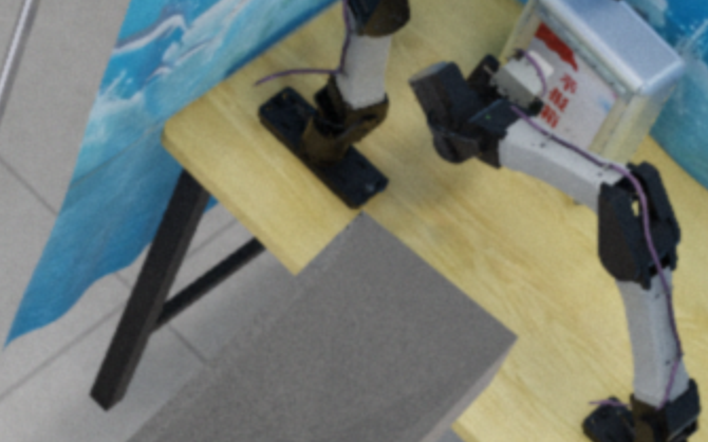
**camera to the spot at x=5, y=436 distance pls
Round it.**
505 cm

**How far is the spot at x=239, y=157 located from the spot at x=339, y=199? Round it.**
15 cm

**What's the length of the vector from the spot at x=5, y=436 to the spot at x=288, y=94? Round it.**
84 cm

**In three-dimensional space, how far apart are the spot at x=440, y=96 and the spot at x=677, y=375? Round it.**
47 cm

**Is the camera more than 1000 cm away from the spot at x=339, y=199? (Y/N)**
N

**Depth to the spot at x=288, y=94, please. Round it.**
453 cm

